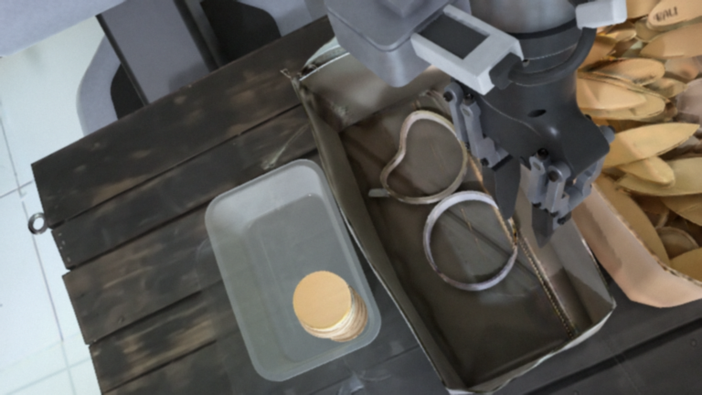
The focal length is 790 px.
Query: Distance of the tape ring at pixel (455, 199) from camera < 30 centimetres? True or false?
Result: false
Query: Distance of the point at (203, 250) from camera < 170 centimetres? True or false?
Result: true
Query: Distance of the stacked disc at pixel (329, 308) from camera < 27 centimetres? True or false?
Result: false
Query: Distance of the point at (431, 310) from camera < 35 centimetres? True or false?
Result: false
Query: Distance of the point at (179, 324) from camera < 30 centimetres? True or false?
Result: false
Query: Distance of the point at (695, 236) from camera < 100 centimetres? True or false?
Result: true
